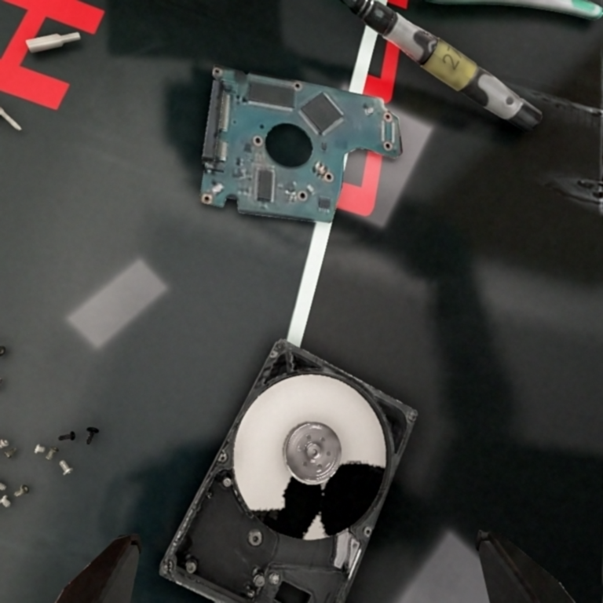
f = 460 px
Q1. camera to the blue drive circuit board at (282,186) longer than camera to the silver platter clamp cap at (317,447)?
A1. Yes.

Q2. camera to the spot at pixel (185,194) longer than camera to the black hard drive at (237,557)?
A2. Yes.

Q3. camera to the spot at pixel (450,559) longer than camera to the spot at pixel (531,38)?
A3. No.

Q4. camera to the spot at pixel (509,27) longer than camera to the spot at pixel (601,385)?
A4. Yes.

